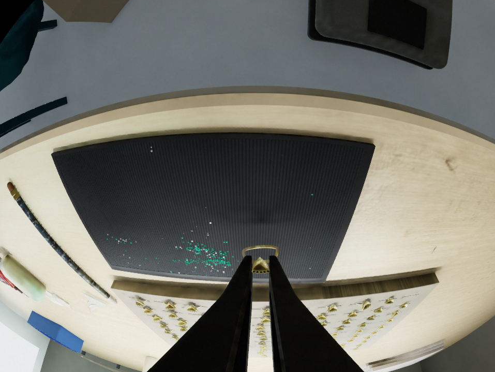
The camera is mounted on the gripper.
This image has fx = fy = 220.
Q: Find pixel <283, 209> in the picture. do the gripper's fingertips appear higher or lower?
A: lower
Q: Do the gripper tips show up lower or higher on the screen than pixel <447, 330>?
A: higher
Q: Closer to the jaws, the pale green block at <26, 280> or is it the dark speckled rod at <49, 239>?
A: the dark speckled rod
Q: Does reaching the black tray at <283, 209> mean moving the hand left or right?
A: right
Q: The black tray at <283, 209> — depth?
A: ~109 millimeters
